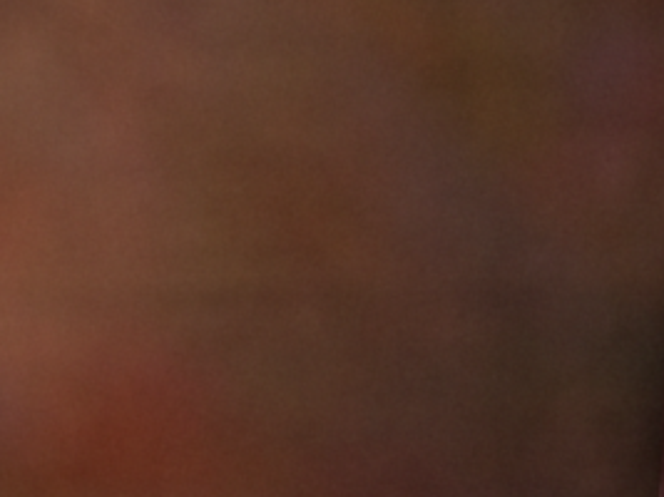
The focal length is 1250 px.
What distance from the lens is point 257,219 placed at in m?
0.061

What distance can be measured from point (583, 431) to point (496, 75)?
0.76 inches

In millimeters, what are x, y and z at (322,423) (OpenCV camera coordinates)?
(-1, 9, 64)

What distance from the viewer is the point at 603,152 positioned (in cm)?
6.1

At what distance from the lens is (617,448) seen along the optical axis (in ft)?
0.215

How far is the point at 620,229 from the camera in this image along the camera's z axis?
0.062 m

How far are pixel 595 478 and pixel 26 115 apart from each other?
0.035m

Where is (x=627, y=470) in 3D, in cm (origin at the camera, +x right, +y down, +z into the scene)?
(1.6, 1.2, 6.6)

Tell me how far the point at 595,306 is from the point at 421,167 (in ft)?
0.038

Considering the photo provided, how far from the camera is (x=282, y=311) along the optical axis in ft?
0.204

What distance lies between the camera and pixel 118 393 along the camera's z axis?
63 mm

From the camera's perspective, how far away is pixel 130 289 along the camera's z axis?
0.061 metres

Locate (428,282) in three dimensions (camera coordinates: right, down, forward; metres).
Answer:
(0.005, 0.002, 0.062)

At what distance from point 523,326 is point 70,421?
23 mm

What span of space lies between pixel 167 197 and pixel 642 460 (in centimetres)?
2.9

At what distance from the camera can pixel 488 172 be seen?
61 millimetres

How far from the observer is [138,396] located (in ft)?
0.207

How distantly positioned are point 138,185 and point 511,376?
0.021 metres
